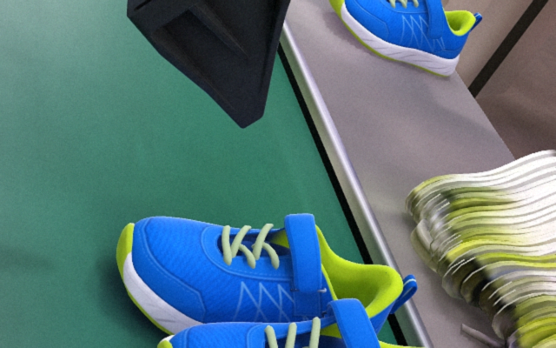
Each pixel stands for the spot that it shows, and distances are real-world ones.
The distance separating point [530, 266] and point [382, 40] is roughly 383 millimeters.
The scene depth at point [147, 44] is 783 millimeters.
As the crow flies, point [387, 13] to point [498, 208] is 326 millimeters.
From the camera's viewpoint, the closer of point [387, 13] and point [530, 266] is point [530, 266].
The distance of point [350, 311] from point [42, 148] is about 231 millimeters.
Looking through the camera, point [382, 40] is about 968 millimeters away.
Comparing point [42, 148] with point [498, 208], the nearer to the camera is point [42, 148].
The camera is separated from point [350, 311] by 485 millimeters.
